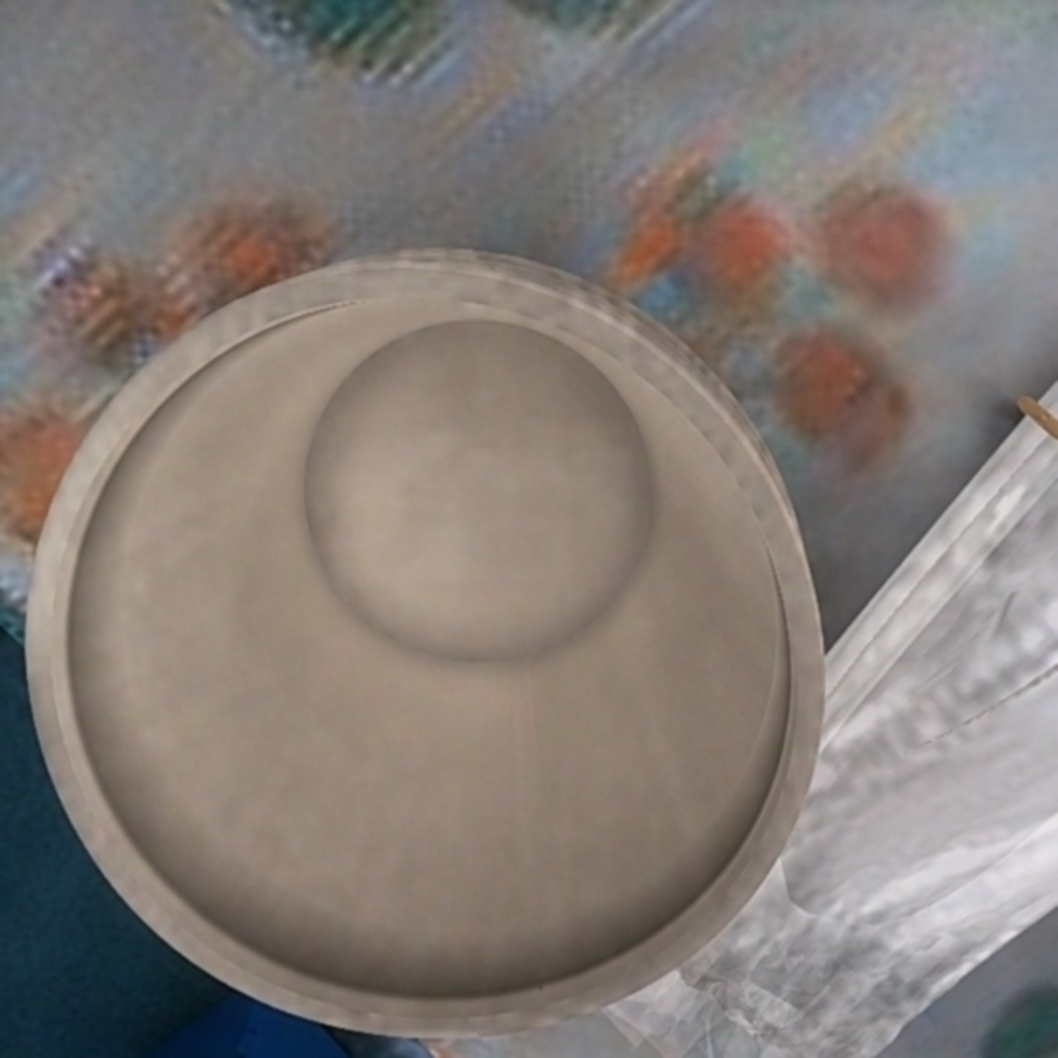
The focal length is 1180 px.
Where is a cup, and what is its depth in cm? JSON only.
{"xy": [278, 708], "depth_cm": 15.2}
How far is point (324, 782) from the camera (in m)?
0.147
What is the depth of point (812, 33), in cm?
18.6
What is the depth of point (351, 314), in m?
0.123
